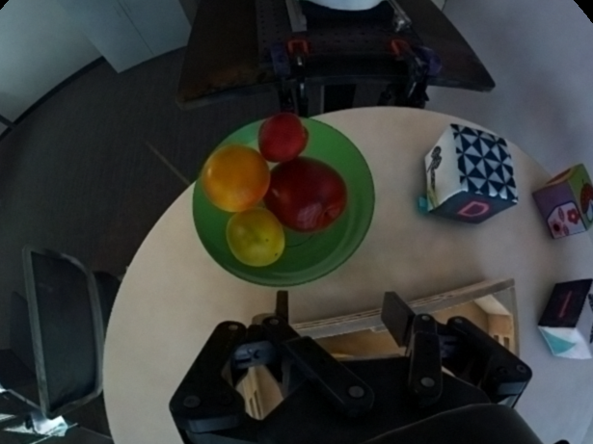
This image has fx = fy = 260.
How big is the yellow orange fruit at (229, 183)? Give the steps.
True size ~ 5.8 cm
Edges: (211, 202), (260, 153)
Apparent size = sqrt((260 - 211)**2 + (202 - 153)**2) = 69 px
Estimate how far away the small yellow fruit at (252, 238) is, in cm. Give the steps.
True size ~ 4.8 cm
Edges: (229, 247), (281, 228)
Apparent size = sqrt((281 - 229)**2 + (247 - 228)**2) = 55 px
Distance from the camera = focal length * true size / apparent size = 260 * 4.8 / 55 = 22.7 cm
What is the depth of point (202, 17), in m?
0.406
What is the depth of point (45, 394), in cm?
32.8
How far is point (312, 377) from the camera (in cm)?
7.9
